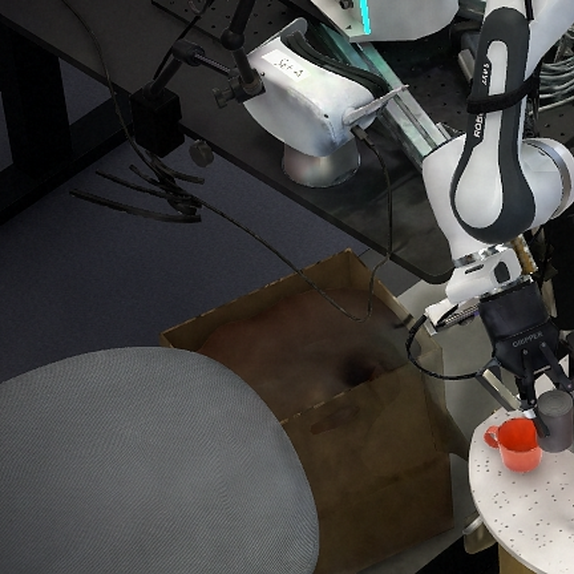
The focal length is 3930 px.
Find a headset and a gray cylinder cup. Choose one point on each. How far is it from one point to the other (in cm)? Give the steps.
Headset: pixel (326, 102), depth ≈ 465.9 cm
Gray cylinder cup: pixel (556, 407), depth ≈ 449.4 cm
Difference in the image plane ≈ 44.6 cm
Depth difference = 465.9 - 449.4 = 16.5 cm
Straight-line distance = sqrt(difference in the image plane^2 + depth difference^2) = sqrt(44.6^2 + 16.5^2) = 47.6 cm
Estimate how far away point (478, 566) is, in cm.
519.7
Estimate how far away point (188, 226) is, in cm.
574.8
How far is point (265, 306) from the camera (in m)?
5.187
